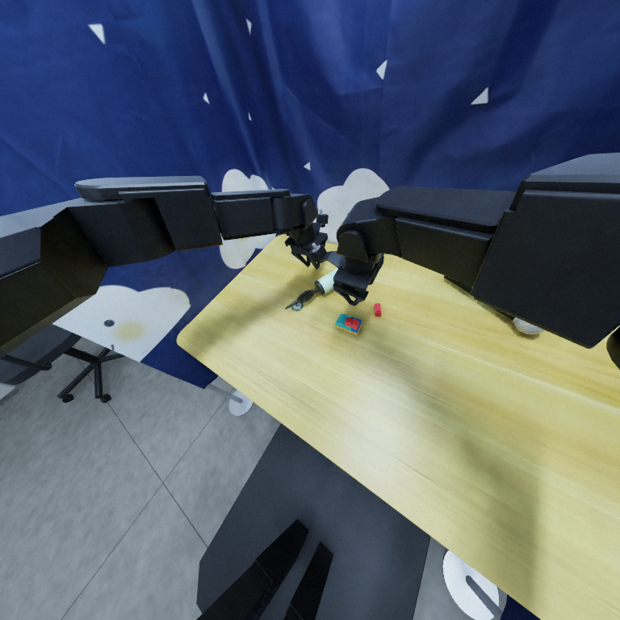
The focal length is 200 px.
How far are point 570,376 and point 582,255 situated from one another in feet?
1.513

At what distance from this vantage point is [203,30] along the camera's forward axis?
0.518 m

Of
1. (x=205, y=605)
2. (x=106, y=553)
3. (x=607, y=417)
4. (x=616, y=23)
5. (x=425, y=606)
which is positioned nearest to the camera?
(x=616, y=23)

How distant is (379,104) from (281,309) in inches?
20.54

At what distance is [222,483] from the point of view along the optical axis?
3.318 ft

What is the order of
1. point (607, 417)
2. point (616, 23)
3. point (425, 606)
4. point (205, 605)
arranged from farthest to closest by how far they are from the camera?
1. point (425, 606)
2. point (205, 605)
3. point (607, 417)
4. point (616, 23)

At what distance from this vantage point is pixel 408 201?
8.91 inches

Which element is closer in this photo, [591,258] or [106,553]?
[591,258]

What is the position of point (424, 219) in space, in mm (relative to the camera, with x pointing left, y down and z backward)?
(-119, -93, -207)

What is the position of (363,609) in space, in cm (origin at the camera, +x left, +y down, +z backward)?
(-15.2, 84.7, -56.4)

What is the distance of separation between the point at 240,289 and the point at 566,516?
0.855 meters

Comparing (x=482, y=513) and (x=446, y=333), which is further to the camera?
(x=446, y=333)

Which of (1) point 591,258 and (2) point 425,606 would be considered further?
(2) point 425,606

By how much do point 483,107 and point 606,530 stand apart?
0.668 metres

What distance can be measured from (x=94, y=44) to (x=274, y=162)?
418mm

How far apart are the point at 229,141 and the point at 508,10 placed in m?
0.652

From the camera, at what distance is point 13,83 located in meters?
0.306

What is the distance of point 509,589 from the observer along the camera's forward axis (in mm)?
264

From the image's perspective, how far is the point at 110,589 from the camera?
87.1 cm

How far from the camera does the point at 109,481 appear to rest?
1127mm

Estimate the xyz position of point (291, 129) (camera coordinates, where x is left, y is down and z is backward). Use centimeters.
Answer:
(4.9, -48.3, -53.4)

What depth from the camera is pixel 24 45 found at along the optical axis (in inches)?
11.85

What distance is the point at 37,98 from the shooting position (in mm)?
325
